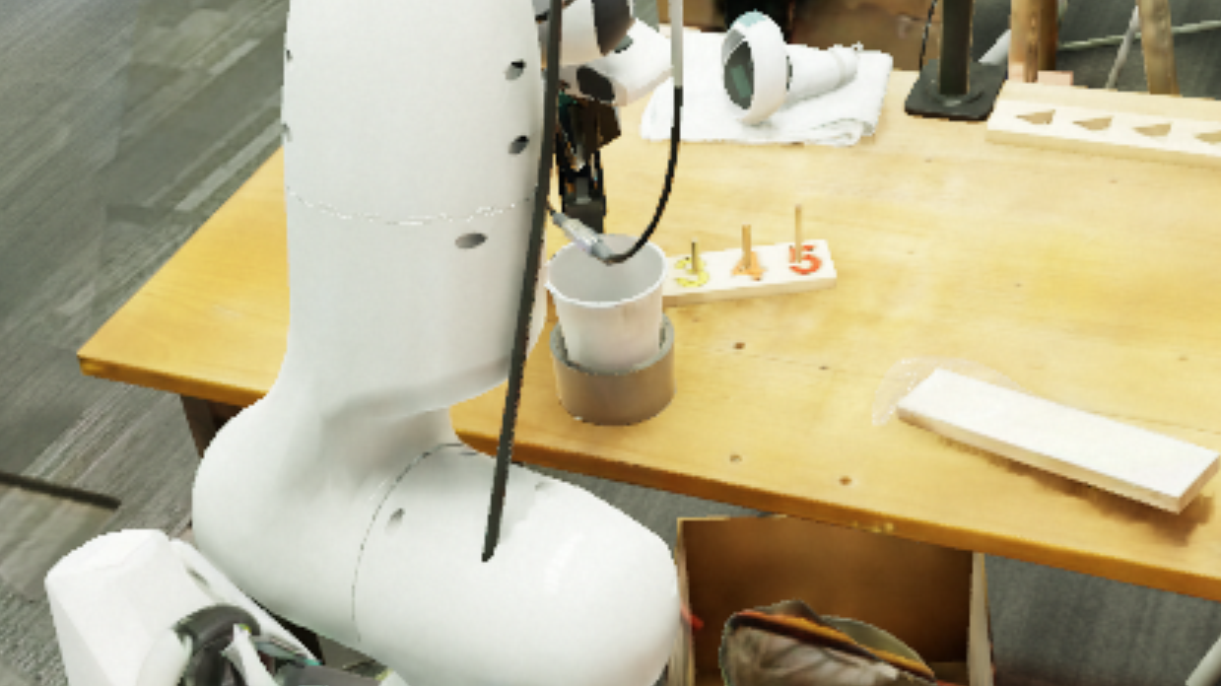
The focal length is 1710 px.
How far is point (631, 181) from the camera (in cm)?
151.1
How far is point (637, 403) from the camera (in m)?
1.240
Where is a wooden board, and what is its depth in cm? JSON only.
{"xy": [1187, 149], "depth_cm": 142.1}
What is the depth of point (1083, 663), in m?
2.128
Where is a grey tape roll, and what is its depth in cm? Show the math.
Pixel: (631, 385)
Edge pixels: (555, 377), (673, 367)
Size in the image = √((673 - 555)² + (377 - 367)²) = 118 px
Physical size ≈ 8.6 cm
Depth = focal length · physical size / size in the image = 1710 · 8.6 / 118 = 124.6 cm
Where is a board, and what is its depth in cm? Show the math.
Pixel: (956, 409)
Edge pixels: (881, 380), (1211, 477)
Size in the image = √((1211 - 881)² + (477 - 380)²) = 344 px
Physical size ≈ 24.3 cm
Depth = focal length · physical size / size in the image = 1710 · 24.3 / 344 = 120.8 cm
